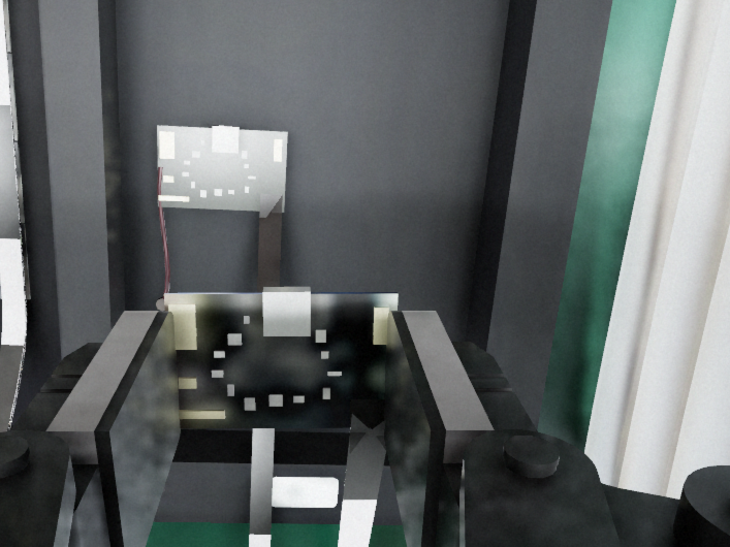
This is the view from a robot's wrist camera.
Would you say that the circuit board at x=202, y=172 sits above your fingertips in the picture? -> Yes.
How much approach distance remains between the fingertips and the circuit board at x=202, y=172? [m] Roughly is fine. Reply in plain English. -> 0.10 m ahead.
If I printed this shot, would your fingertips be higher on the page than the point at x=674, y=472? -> Yes.
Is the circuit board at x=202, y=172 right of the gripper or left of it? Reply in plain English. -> The circuit board at x=202, y=172? left.
